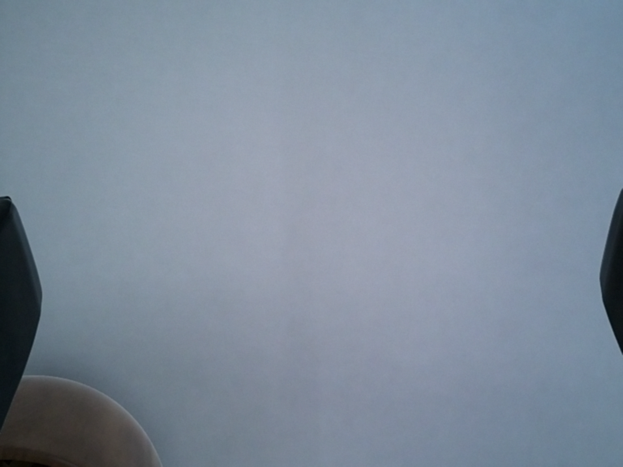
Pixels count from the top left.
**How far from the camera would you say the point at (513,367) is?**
Roughly 0.267 metres

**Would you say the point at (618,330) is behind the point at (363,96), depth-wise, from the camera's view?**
No

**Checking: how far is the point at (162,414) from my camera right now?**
Roughly 0.237 metres

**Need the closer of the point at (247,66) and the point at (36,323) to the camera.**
The point at (36,323)

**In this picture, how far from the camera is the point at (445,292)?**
Roughly 0.260 metres

